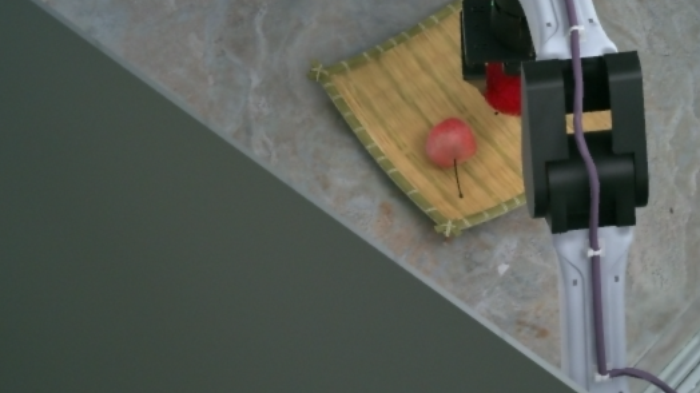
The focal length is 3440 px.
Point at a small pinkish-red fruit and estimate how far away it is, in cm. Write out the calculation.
Pixel: (448, 137)
Edge pixels: (442, 166), (475, 141)
Apparent size = sqrt((475 - 442)^2 + (166 - 141)^2) = 41 px
Physical size: about 3.6 cm
Depth = focal length * physical size / apparent size = 3440 * 3.6 / 41 = 302.0 cm
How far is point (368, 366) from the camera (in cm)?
203.1
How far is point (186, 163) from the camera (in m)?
2.00
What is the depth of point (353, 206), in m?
3.03
